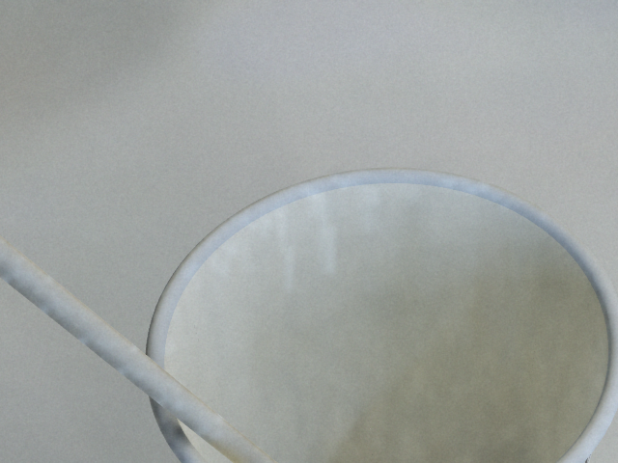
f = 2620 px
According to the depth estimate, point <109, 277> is 64.6 centimeters from the camera.
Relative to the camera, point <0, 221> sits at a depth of 66.1 centimeters.
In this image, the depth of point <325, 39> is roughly 70.2 centimeters.
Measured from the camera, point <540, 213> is 49.8 centimeters away.
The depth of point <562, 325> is 50.4 centimeters.
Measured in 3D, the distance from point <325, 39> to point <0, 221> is 10.4 centimeters.
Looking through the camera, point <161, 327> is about 48.3 centimeters away.
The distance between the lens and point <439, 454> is 55.2 centimeters.
